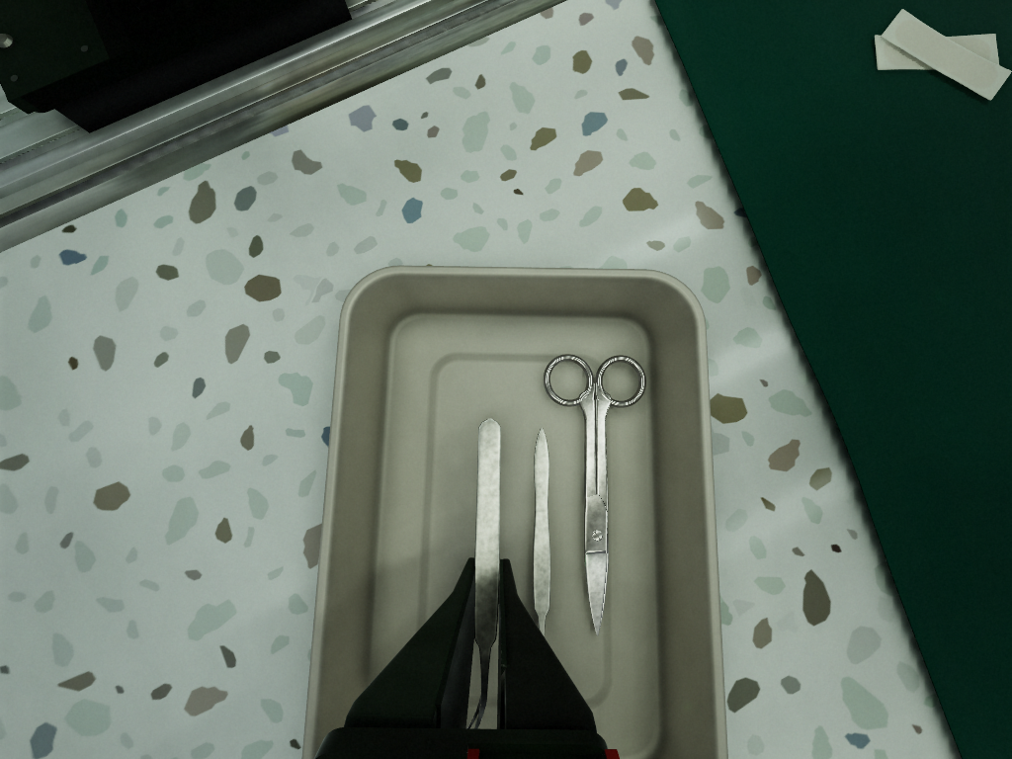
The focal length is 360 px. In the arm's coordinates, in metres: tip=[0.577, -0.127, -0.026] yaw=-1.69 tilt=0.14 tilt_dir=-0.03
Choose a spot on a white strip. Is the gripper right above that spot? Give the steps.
White strip: pixel (931, 45)
Where the gripper would land: (491, 558)
Offset right in the picture: about 0.260 m
Offset up in the picture: about 0.291 m
Picture right, in the arm's axes = (cos(yaw), sin(yaw)) = (cos(-1.69), sin(-1.69)) = (-0.119, -0.993)
Picture up, in the arm's axes = (-sin(yaw), cos(yaw)) = (0.993, -0.119)
Move = offset right * picture right + offset up * picture up = 0.260 * (-0.119, -0.993) + 0.291 * (0.993, -0.119) = (0.258, -0.293) m
Target = tip + move = (0.577, -0.127) + (0.258, -0.293) = (0.835, -0.420) m
Distance to move = sqrt(0.258^2 + (-0.293)^2) = 0.390 m
Lined up (within 0.02 m)? 0.390 >= 0.02, so no
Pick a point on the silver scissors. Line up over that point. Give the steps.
Silver scissors: pixel (596, 442)
Where the gripper would land: (491, 558)
Offset right in the picture: about 0.054 m
Offset up in the picture: about 0.059 m
Picture right, in the arm's axes = (cos(yaw), sin(yaw)) = (cos(-1.69), sin(-1.69)) = (-0.119, -0.993)
Picture up, in the arm's axes = (-sin(yaw), cos(yaw)) = (0.993, -0.119)
Move = offset right * picture right + offset up * picture up = 0.054 * (-0.119, -0.993) + 0.059 * (0.993, -0.119) = (0.052, -0.061) m
Target = tip + move = (0.577, -0.127) + (0.052, -0.061) = (0.629, -0.188) m
Distance to move = sqrt(0.052^2 + (-0.061)^2) = 0.080 m
Lined up before the move (within 0.02 m)? 0.080 >= 0.02, so no
